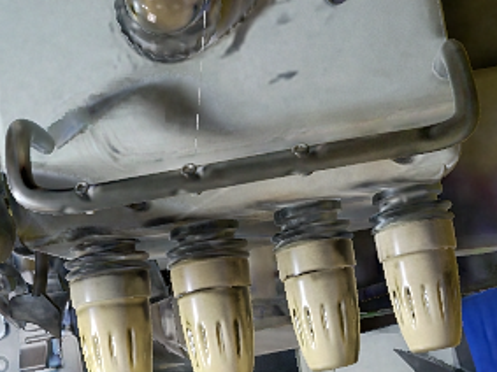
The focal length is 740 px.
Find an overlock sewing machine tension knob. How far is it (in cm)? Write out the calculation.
Location: (113, 343)
Edge pixels: (81, 339), (150, 327)
Size in pixels = sqrt((150 - 81)**2 + (339 - 327)**2) = 70 px
Physical size ~ 1.9 cm
Depth = focal length * physical size / size in pixels = 740 * 1.9 / 70 = 20.1 cm
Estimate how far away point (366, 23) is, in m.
0.186
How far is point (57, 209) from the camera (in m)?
0.164
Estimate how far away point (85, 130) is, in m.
0.188
